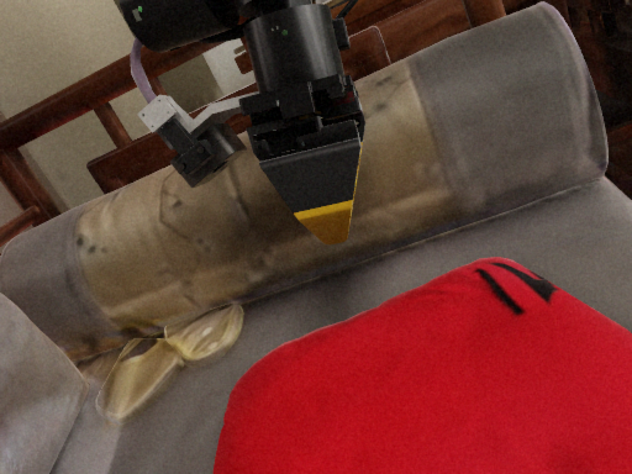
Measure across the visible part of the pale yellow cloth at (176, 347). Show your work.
True size ~ 14.9 cm
Opposite edges: (96, 404), (239, 304)
Size in the image = sqrt((239 - 96)**2 + (404 - 304)**2) = 174 px
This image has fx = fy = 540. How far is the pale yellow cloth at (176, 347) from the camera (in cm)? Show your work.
Distance from the camera = focal length * true size / size in the image = 540 * 14.9 / 174 = 46.2 cm
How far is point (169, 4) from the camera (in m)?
0.34
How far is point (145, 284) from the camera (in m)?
0.51
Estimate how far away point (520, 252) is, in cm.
40.0
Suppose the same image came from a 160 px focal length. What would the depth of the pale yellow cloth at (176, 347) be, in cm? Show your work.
Distance from the camera = focal length * true size / size in the image = 160 * 14.9 / 174 = 13.7 cm
